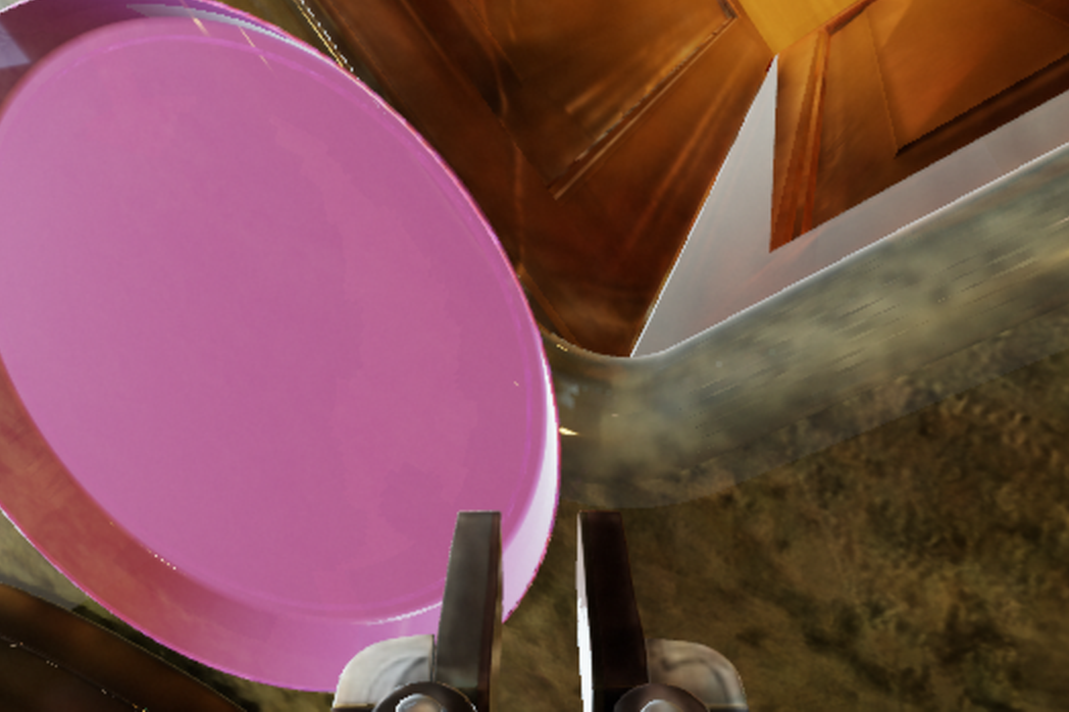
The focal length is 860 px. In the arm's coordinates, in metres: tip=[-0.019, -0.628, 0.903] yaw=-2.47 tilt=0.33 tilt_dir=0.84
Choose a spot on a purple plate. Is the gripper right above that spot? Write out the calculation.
Purple plate: at (137, 215)
Going straight down, the gripper lands at: (800, 8)
Offset right in the picture ~ -0.124 m
Offset up in the picture ~ 0.029 m, ignoring height (the point only appears below the landing spot because of the viewpoint)
Picture right, in the arm's axes = (cos(yaw), sin(yaw)) = (cos(-2.47), sin(-2.47)) = (-0.783, -0.622)
Picture up, in the arm's axes = (-sin(yaw), cos(yaw)) = (0.622, -0.783)
Move = offset right * picture right + offset up * picture up = -0.124 * (-0.783, -0.622) + 0.029 * (0.622, -0.783) = (0.115, 0.054) m
New position = tip + move = (-0.019, -0.628) + (0.115, 0.054) = (0.096, -0.574) m
Length of the move = sqrt(0.115**2 + 0.054**2) = 0.127 m
Lined up (within 0.02 m)? 0.127 >= 0.02, so no
